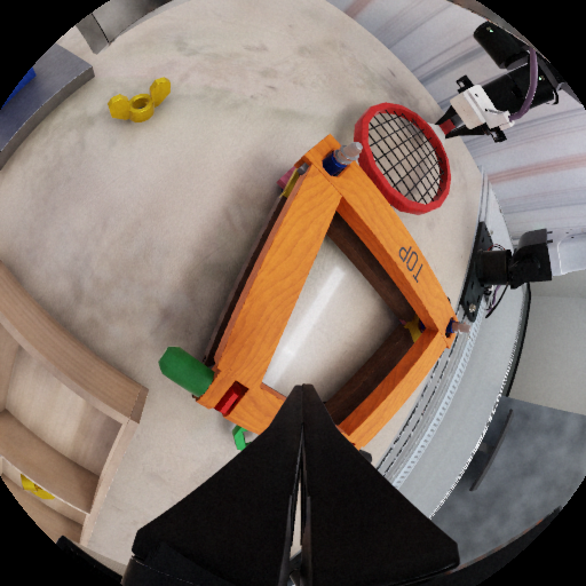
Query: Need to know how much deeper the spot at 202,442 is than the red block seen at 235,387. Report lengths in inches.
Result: 1.6 in
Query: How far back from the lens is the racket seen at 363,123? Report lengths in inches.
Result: 7.1 in
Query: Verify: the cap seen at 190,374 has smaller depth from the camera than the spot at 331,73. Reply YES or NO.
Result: YES
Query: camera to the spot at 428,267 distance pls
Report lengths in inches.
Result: 6.9 in
